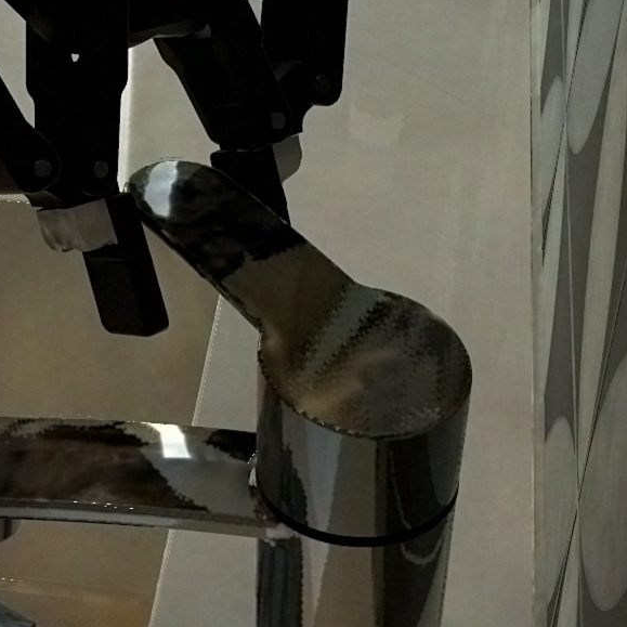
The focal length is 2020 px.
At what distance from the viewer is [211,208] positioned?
525 mm

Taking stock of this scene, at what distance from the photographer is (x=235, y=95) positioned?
54.0 centimetres

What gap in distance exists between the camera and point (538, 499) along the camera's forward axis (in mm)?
678

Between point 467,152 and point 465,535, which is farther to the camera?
point 467,152

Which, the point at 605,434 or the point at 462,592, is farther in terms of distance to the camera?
the point at 462,592

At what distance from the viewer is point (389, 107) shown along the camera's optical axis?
2.908ft

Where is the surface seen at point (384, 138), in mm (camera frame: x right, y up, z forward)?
(31, 75, 865)

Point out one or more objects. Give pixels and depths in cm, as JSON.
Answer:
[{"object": "chrome tap", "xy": [355, 613], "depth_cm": 50.1}, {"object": "faucet handle", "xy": [340, 382], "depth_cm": 47.9}]

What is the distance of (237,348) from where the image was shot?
2.415ft

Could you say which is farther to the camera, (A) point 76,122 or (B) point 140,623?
(B) point 140,623

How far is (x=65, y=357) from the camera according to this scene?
80.3 cm

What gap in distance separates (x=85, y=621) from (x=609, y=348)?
1.034ft

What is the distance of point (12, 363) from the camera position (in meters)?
0.803

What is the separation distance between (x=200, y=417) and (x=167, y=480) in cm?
19.6

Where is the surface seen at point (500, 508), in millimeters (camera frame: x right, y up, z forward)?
(63, -65, 675)

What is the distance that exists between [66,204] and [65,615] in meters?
0.331

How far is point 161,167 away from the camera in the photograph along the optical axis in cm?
53.9

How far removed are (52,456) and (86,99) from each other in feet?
0.301
